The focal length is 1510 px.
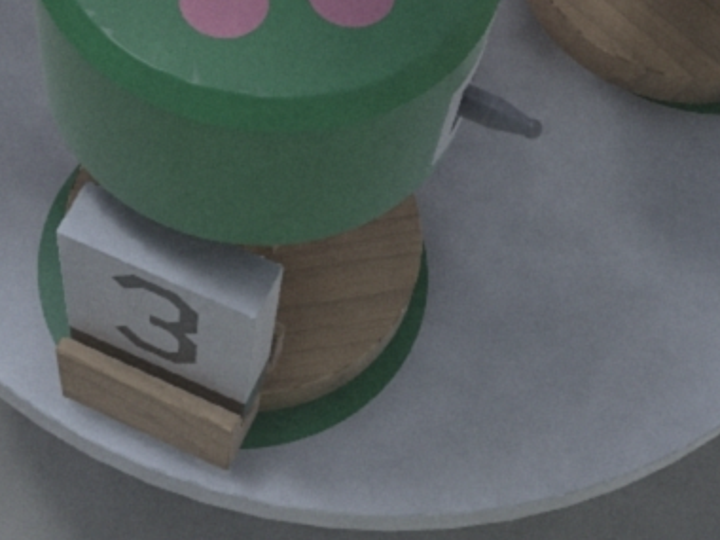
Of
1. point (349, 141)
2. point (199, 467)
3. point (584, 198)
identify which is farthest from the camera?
point (584, 198)

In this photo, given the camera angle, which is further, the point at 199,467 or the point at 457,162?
the point at 457,162

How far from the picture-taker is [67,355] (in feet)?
0.645

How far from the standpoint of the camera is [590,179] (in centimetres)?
23.7

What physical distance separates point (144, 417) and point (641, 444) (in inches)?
2.80

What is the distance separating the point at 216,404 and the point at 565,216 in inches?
2.60

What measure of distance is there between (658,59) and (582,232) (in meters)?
0.031

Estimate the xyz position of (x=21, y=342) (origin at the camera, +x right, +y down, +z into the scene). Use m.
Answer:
(-0.048, 0.010, 0.214)

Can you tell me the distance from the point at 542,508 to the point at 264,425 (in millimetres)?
42

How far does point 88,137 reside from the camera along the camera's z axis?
16.4 cm

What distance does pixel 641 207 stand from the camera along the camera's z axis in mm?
236

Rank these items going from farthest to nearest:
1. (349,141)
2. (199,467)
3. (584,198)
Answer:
(584,198) > (199,467) > (349,141)

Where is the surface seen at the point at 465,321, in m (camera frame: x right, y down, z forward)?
(0.015, 0.008, 0.224)

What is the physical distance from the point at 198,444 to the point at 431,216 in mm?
53

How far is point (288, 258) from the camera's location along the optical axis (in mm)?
217

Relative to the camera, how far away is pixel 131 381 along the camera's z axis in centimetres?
19.6

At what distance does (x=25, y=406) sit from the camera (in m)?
0.212

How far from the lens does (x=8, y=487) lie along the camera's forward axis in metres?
0.287

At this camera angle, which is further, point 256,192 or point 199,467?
point 199,467

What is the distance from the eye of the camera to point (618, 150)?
241 millimetres

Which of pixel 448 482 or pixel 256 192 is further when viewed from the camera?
pixel 448 482

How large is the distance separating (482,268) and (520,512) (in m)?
0.037

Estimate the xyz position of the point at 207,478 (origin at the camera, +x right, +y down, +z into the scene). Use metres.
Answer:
(-0.021, 0.029, 0.208)
